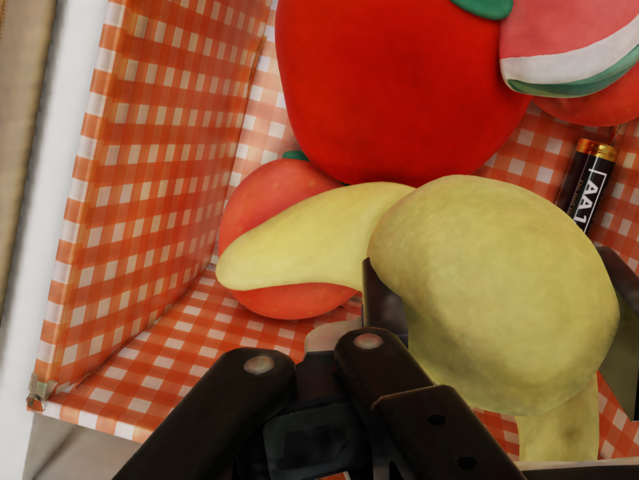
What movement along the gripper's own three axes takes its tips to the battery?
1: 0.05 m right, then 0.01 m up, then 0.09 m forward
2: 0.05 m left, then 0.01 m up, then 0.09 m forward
1: 0.05 m right, then 0.01 m up, then 0.09 m forward
